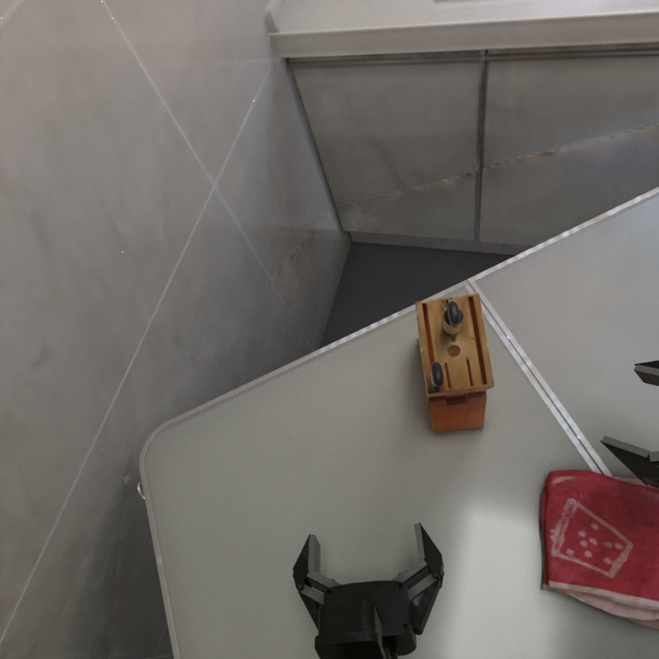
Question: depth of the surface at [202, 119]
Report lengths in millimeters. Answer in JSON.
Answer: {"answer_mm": 892}

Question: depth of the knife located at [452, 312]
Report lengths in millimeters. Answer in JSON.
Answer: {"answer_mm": 471}

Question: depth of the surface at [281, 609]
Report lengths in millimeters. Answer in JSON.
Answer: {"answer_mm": 650}

